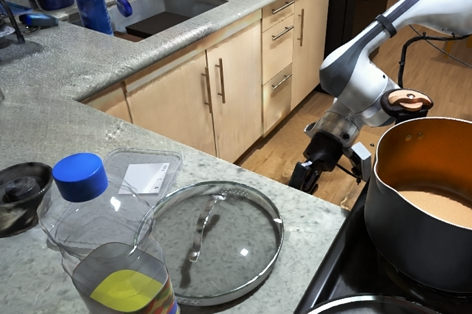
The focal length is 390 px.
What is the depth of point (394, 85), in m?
0.74
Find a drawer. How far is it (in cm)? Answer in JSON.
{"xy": [274, 115], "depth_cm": 212.0}
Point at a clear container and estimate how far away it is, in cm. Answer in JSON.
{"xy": [120, 226], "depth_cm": 34.7}
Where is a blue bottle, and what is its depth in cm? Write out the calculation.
Position in the image: (88, 5)
Edges: (78, 12), (106, 5)
Size in the image = √((106 − 78)² + (12 − 5)²) = 29 px
Physical size ≈ 9.6 cm
Distance from the camera = focal length × physical size / size in the image = 390 × 9.6 / 29 = 129.1 cm
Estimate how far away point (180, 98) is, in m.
1.39
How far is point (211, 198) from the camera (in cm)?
59.0
